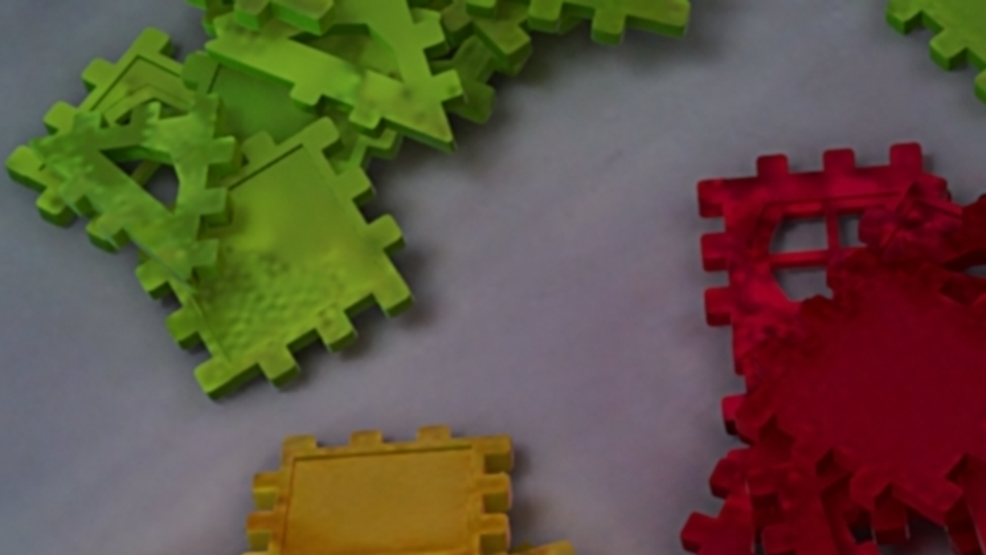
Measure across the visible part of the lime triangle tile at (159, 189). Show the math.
Actual span ≈ 3.6 cm
Endpoints: (96, 225), (239, 146)
Apparent span = √((239 - 96)² + (225 - 146)²) = 163 px
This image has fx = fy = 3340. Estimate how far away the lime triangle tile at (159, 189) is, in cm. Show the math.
Distance = focal length · actual span / apparent span = 3340 · 3.6 / 163 = 73.8 cm
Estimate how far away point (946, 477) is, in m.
0.66
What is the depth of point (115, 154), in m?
0.74
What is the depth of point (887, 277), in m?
0.68
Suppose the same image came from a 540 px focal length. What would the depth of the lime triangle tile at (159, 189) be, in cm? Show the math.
Distance = focal length · actual span / apparent span = 540 · 3.6 / 163 = 11.9 cm
